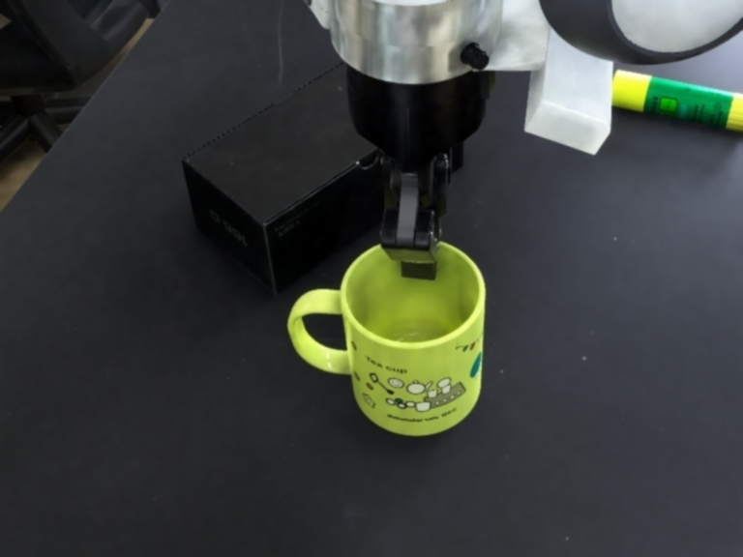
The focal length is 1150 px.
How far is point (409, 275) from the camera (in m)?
0.716
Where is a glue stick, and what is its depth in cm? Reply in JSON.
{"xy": [694, 101], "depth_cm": 94.5}
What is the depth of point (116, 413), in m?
0.794
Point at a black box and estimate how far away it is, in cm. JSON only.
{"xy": [282, 169], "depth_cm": 83.9}
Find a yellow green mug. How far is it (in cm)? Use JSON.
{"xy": [436, 374], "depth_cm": 67.7}
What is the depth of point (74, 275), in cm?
88.2
